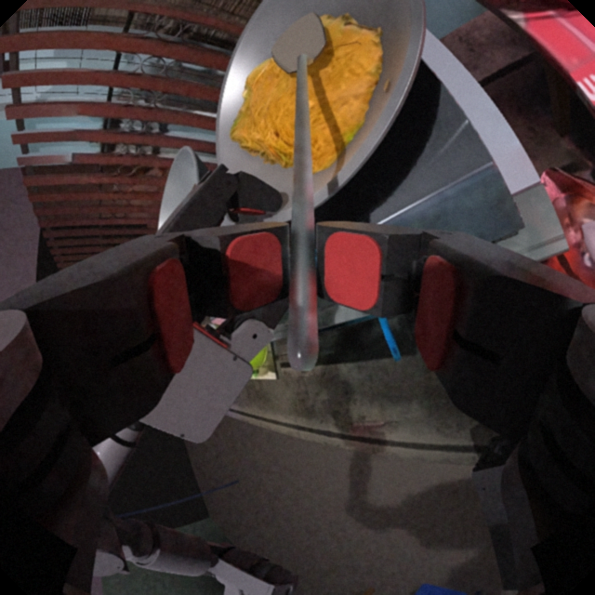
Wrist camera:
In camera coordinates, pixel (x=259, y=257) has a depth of 123 millimeters.
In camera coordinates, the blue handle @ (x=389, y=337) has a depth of 627 millimeters.
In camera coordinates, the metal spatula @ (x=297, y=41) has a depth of 226 millimeters.
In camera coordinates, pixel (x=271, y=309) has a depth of 298 millimeters.
